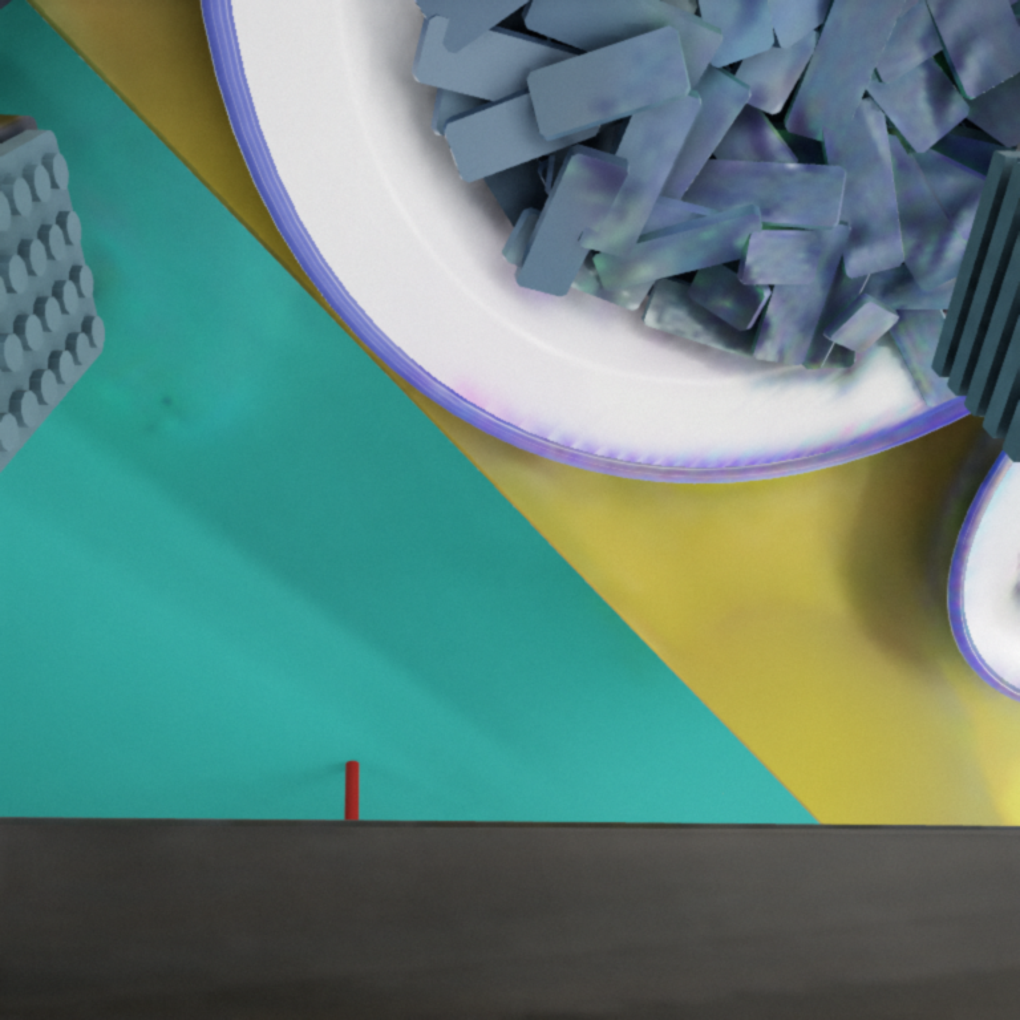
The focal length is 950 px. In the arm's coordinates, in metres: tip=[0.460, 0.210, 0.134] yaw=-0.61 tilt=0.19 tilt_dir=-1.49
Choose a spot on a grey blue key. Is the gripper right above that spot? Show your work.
Grey blue key: at (550, 239)
Where the gripper would land: (465, 21)
Error right in the image ≈ 0.016 m
Error up in the image ≈ -0.040 m
Image right, in the arm's axes = (cos(yaw), sin(yaw)) = (cos(-0.61), sin(-0.61)) = (0.820, -0.573)
Image up, in the arm's axes = (-sin(yaw), cos(yaw)) = (0.573, 0.820)
Move = error right · image right + error up · image up = 0.016 · (0.820, -0.573) + (-0.040) · (0.573, 0.820) = (-0.010, -0.042) m
New position = tip + move = (0.460, 0.210) + (-0.010, -0.042) = (0.450, 0.168) m
Length of the move = √((-0.010)² + (-0.042)²) = 0.043 m
Lined up (within 0.02 m)? 0.043 ≥ 0.02, so no
